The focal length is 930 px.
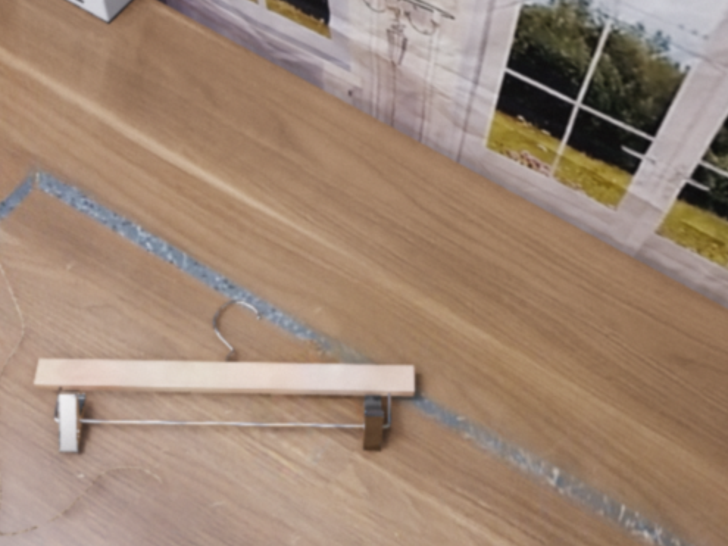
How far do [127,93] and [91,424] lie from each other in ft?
1.25

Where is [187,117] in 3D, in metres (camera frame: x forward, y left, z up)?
(1.023, 0.194, 0.171)

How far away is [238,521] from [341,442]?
11.7 centimetres

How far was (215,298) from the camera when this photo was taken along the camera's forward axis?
3.029ft

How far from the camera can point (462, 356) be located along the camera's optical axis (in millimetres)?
911

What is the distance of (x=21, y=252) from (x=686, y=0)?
65.4 cm

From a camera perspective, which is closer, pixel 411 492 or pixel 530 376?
pixel 411 492

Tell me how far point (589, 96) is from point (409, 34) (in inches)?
7.19

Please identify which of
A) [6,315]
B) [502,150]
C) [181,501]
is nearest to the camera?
[181,501]

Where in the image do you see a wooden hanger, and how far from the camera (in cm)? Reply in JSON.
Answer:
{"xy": [380, 386], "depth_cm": 87.0}

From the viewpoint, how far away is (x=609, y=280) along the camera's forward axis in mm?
960

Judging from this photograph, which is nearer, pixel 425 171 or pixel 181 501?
pixel 181 501

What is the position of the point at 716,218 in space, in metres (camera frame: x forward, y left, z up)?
(0.870, -0.326, 0.050)

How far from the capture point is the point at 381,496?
33.14 inches

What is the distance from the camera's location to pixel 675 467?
87.2cm

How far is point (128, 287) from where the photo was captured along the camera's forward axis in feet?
3.03

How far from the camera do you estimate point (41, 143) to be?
995mm

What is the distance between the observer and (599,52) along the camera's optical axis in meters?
0.78
